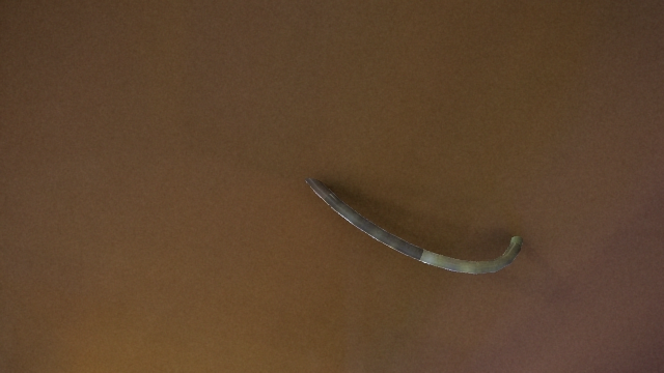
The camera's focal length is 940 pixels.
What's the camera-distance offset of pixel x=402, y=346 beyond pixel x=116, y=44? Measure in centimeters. 12.2 centimetres
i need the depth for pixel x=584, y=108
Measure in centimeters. 25.5 centimetres
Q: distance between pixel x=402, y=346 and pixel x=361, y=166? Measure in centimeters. 12.4 centimetres
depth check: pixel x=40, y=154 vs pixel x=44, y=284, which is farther Pixel x=44, y=284
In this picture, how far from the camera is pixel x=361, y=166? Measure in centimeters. 29.7 centimetres
